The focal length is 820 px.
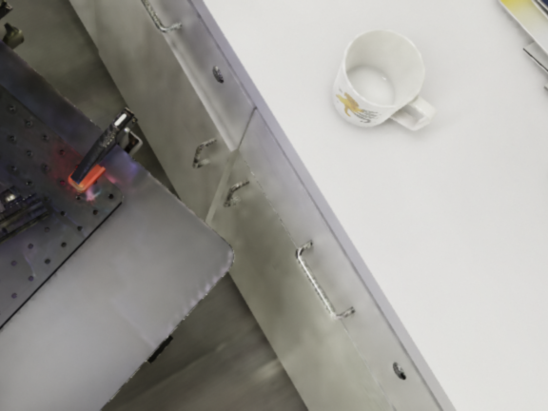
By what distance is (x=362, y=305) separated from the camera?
1.02 metres

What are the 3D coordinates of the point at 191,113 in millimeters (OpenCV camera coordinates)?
(-126, -141, 1269)

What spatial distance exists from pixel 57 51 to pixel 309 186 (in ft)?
3.48

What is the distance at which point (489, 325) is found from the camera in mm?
946

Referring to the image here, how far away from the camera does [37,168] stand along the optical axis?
94.5cm

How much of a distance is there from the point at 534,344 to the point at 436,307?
0.406 feet

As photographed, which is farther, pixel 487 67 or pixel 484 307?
pixel 487 67

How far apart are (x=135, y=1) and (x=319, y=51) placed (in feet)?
1.26

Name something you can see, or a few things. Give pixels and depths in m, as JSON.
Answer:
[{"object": "white mug", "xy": [372, 81], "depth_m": 0.987}]

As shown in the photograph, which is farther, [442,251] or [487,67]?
[487,67]

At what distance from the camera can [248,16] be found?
3.257 feet

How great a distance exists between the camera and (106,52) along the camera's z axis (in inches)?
65.75

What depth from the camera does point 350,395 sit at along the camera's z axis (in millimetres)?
1283

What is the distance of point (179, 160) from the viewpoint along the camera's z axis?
5.006ft

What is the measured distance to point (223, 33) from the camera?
0.98m

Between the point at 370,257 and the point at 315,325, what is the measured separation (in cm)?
35.1

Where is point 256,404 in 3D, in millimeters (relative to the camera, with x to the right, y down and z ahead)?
(-37, 417, 1724)

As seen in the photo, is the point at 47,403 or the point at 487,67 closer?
the point at 47,403
